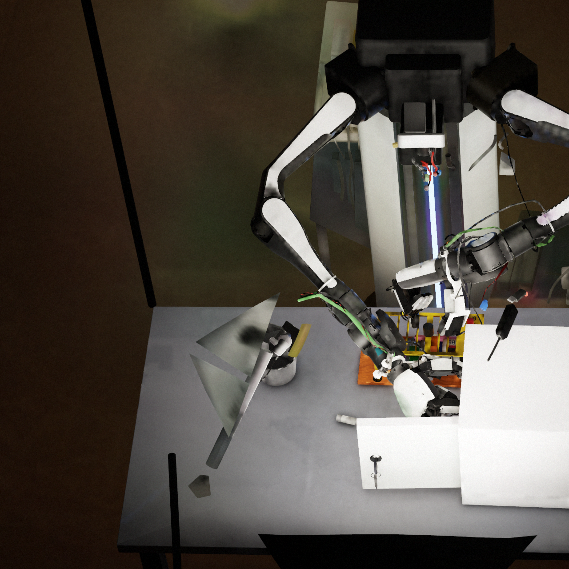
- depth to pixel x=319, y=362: 4.5 metres.
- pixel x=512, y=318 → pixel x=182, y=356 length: 0.8 metres.
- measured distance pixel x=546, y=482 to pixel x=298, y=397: 0.6 metres.
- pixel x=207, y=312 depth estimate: 4.6 metres.
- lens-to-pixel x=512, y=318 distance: 4.1 metres.
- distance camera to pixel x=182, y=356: 4.6 metres.
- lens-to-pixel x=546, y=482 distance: 4.2 metres.
